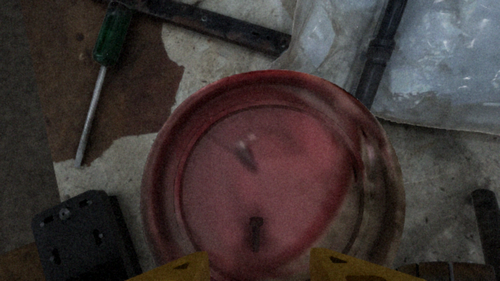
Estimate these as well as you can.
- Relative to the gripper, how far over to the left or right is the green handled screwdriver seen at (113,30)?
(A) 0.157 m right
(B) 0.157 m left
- B
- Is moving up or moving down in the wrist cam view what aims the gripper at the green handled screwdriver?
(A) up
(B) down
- A
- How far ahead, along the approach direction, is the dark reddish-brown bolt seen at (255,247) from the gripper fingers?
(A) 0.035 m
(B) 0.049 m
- A
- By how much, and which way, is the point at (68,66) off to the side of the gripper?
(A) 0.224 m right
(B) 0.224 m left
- B
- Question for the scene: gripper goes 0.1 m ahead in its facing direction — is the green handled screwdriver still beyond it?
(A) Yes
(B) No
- A
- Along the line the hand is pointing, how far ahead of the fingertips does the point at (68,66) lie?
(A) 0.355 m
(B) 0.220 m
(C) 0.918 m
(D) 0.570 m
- B
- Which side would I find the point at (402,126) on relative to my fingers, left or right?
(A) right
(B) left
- A
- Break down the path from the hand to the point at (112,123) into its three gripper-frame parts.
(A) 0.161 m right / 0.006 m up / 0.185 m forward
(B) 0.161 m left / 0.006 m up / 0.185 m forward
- B
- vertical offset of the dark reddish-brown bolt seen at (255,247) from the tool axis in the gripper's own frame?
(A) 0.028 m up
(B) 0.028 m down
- B
